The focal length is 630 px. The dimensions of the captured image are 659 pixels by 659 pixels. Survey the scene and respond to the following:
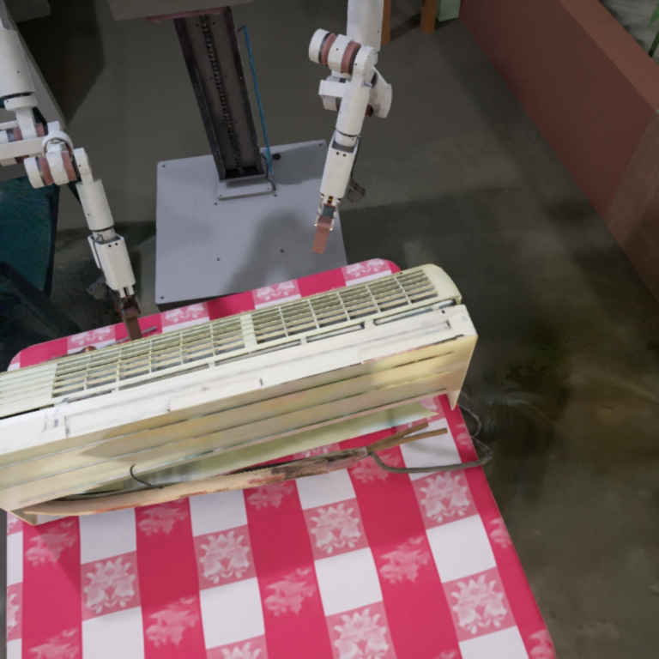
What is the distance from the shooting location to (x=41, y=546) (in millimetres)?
1090

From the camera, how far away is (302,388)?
3.061 ft

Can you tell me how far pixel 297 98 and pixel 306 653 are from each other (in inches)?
92.32

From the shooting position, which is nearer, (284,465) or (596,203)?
(284,465)

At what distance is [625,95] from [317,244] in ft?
4.706

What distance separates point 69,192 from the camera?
100.57 inches

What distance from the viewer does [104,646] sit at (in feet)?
3.293

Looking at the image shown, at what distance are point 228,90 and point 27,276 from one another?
2.496 ft

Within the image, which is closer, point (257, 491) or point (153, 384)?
point (153, 384)

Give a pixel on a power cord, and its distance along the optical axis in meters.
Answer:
(383,465), 1.053 meters

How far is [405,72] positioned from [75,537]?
2.412 meters

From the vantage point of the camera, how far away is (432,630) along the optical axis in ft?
3.238

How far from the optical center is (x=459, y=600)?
100.7 centimetres

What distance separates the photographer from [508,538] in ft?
3.450

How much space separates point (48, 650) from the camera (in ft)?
3.297

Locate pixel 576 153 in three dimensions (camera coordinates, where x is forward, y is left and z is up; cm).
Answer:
(236.2, -92.6, 66.2)

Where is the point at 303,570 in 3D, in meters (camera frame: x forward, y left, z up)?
(1.045, 0.043, -0.400)

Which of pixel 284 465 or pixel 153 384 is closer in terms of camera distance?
pixel 153 384
